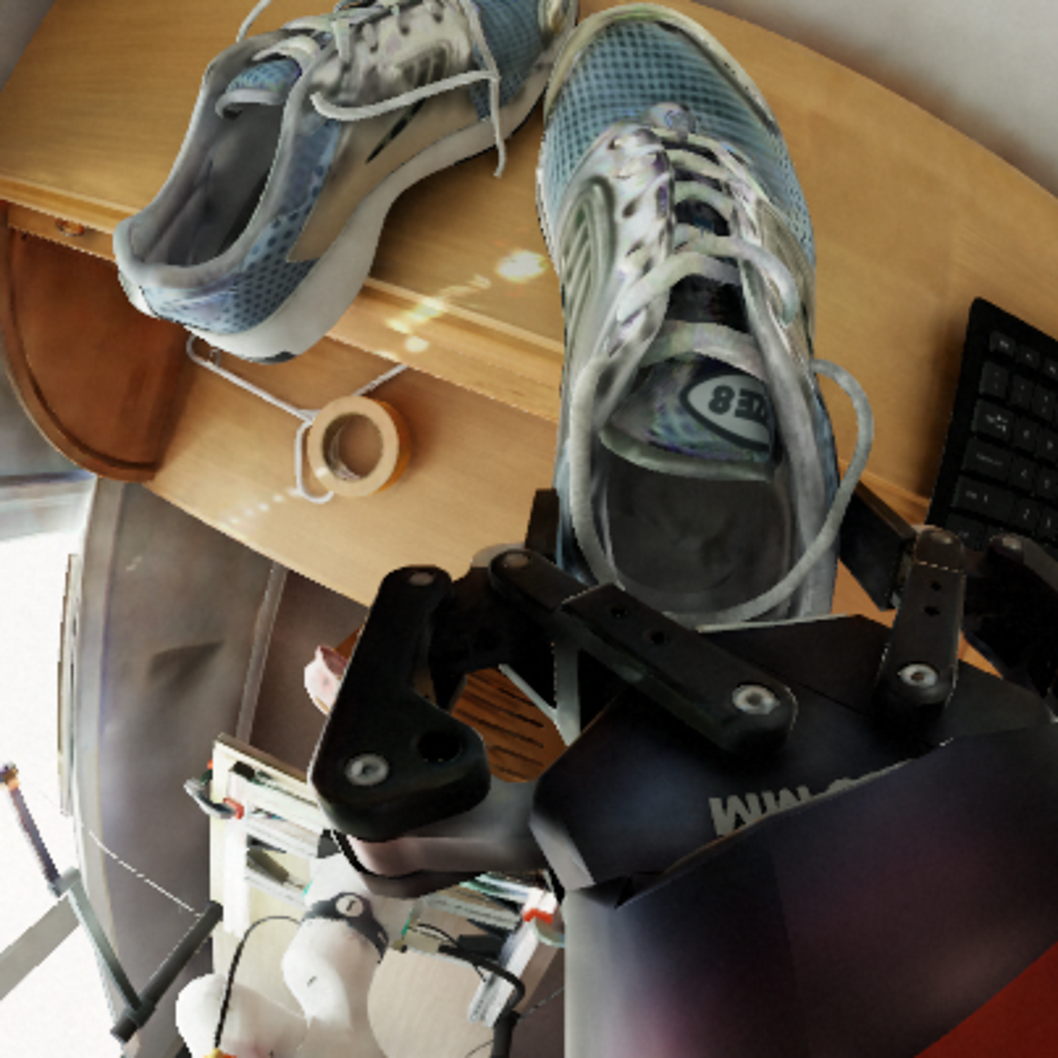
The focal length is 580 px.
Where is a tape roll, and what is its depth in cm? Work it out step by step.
Position in the image: (318, 437)
Endpoints: (359, 396), (359, 495)
Span in pixels = 495 − 396 = 99 px
Physical span ≈ 11.4 cm
Distance from the camera = focal length × physical span ÷ span in pixels = 580 × 11.4 ÷ 99 = 66.8 cm
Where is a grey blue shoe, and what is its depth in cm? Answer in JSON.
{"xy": [683, 447], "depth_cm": 12.6}
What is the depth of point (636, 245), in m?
0.136
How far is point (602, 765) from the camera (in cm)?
6.7
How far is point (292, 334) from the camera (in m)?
0.239
